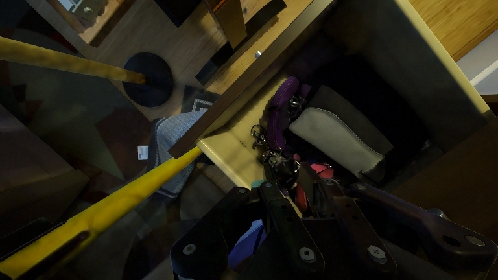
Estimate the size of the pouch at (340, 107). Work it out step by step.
Actual span ≈ 22.5 cm
Endpoints: (309, 77), (398, 163)
Span in pixels = √((398 − 309)² + (163 − 77)²) = 124 px
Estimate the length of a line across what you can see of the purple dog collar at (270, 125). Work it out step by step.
Actual span ≈ 14.9 cm
Endpoints: (263, 159), (279, 86)
Span in pixels = √((279 − 263)² + (159 − 86)²) = 75 px
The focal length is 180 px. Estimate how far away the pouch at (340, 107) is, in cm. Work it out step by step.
Distance from the camera = focal length × actual span ÷ span in pixels = 180 × 22.5 ÷ 124 = 32.7 cm
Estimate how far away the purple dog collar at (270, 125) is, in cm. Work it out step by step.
Distance from the camera = focal length × actual span ÷ span in pixels = 180 × 14.9 ÷ 75 = 35.8 cm
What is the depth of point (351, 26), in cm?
27.7
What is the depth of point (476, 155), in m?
0.176
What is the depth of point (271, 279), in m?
0.063
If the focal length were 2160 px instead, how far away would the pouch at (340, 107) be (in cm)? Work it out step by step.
Distance from the camera = focal length × actual span ÷ span in pixels = 2160 × 22.5 ÷ 124 = 391.9 cm
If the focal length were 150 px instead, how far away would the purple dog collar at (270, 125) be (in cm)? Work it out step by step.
Distance from the camera = focal length × actual span ÷ span in pixels = 150 × 14.9 ÷ 75 = 29.8 cm
